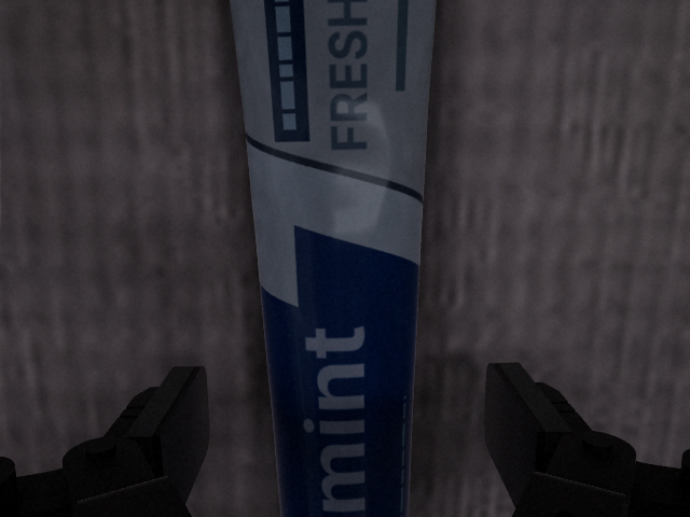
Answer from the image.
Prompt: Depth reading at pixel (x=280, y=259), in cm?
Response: 13.8 centimetres.

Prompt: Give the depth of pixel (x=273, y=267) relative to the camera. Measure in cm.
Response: 13.9 centimetres.

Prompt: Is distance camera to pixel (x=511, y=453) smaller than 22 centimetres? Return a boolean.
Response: True

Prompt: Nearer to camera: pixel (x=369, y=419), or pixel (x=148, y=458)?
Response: Pixel (x=148, y=458).

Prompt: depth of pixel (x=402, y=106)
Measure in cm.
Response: 13.4 centimetres.

